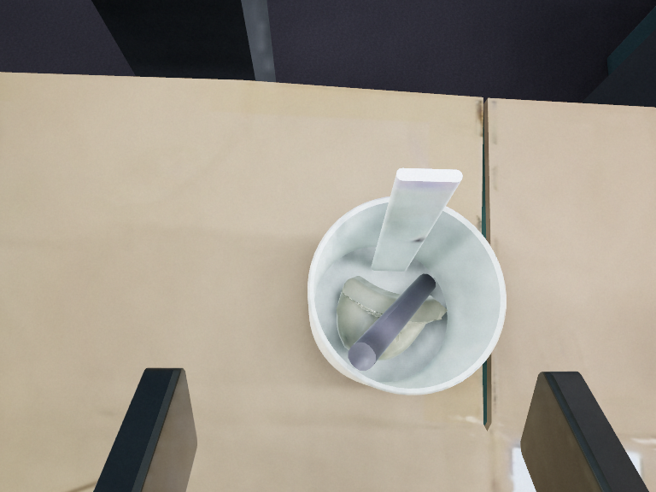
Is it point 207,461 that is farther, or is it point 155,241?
point 155,241

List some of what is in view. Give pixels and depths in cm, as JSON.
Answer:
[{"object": "white flat stick", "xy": [408, 230], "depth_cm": 21.8}, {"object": "dark cylindrical rod", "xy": [387, 322], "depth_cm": 23.3}]

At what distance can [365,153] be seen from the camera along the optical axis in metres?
0.328

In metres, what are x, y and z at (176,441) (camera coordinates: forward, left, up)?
(0.090, 0.026, -0.033)

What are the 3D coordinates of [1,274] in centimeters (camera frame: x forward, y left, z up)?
(30.3, 18.5, -1.6)

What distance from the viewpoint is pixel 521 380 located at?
300 millimetres

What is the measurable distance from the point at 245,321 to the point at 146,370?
210mm

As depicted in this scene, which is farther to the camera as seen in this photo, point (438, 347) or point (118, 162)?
point (118, 162)

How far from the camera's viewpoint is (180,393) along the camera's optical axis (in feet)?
0.305

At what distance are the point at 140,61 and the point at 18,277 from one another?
0.322m

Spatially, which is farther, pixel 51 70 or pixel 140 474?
pixel 51 70

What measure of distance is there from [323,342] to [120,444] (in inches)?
5.43

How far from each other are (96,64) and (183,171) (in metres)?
0.992

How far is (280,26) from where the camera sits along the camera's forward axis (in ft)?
3.908

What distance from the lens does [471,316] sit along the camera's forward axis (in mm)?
259

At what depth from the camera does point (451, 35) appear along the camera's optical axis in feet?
3.942

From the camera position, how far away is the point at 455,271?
0.271m

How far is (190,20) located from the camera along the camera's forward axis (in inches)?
18.97
